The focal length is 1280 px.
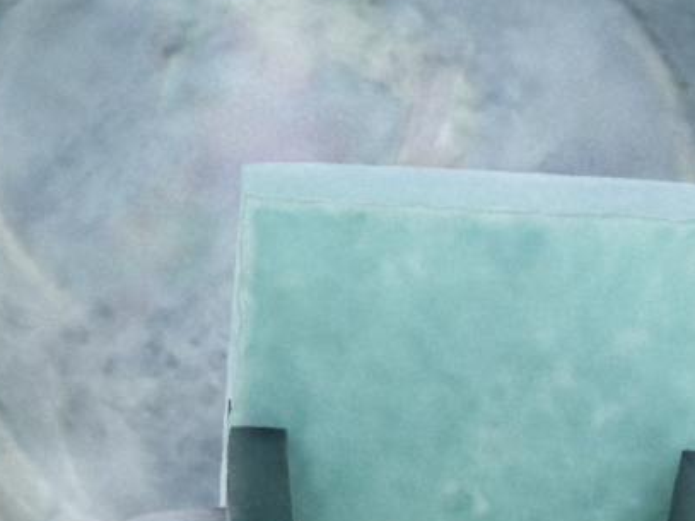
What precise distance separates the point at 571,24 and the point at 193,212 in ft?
0.237

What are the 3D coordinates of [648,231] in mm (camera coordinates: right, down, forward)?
(34, -3, 147)

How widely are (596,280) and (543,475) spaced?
0.081 feet

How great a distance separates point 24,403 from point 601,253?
125mm

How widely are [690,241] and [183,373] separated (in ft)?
0.367

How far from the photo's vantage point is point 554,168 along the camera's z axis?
229 mm

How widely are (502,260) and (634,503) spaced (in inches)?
1.39

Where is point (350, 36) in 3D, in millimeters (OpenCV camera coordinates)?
(1, -38, 219)

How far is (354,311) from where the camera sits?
5.80 inches

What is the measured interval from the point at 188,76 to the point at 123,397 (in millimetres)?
60

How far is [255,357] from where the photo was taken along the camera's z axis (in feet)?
0.487

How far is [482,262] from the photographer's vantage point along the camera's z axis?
146 mm

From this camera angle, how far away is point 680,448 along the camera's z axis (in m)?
0.155

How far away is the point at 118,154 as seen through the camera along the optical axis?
0.220 m

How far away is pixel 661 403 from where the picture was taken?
6.04 inches

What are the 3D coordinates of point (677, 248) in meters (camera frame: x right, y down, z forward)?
(0.037, -0.001, 0.148)

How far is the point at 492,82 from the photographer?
22.4 cm

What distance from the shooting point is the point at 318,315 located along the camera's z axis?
14.8 cm
